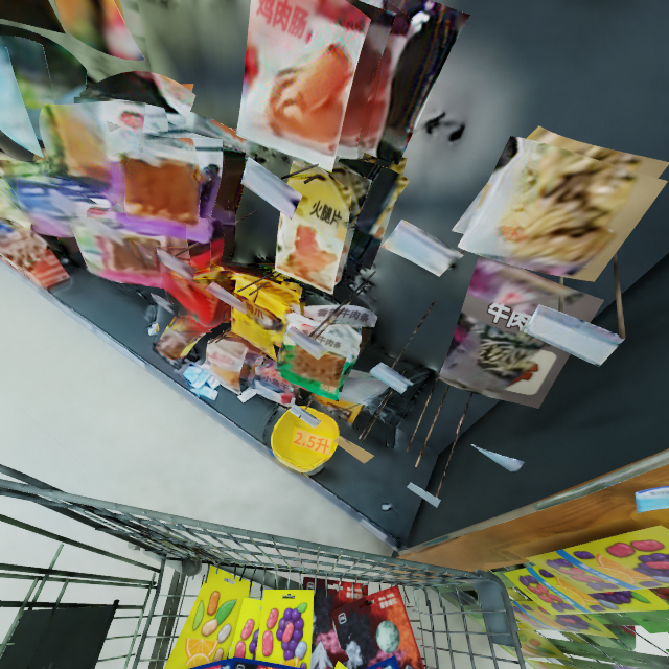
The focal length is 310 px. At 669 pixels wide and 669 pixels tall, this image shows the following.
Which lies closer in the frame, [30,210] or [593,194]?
[593,194]

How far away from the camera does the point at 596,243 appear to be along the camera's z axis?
360 millimetres

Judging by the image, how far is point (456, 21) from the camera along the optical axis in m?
0.386

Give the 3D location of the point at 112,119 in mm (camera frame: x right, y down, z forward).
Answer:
(-414, -400, 581)

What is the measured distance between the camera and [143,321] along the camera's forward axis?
1.327 m

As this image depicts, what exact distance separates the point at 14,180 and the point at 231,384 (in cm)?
95.1

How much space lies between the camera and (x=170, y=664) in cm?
53.9

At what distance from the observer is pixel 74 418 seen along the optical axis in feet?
3.921

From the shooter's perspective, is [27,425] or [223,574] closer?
[223,574]

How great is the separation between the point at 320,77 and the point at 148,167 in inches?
15.97

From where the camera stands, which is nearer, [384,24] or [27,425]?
[384,24]

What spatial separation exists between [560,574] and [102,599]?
1.157 m

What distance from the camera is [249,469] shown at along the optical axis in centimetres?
118.2

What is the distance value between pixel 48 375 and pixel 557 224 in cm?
173.6

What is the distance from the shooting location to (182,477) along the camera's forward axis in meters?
1.128

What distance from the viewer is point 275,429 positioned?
3.402 feet

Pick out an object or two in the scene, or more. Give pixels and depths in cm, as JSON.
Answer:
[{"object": "hanging beige packet", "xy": [533, 201], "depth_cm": 36.3}, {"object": "grey wire shopping cart", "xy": [69, 637], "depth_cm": 42.9}, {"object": "hanging snack packet", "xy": [312, 49], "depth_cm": 38.6}]

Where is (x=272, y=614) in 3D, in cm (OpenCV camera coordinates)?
(-11.6, 52.2, 58.2)
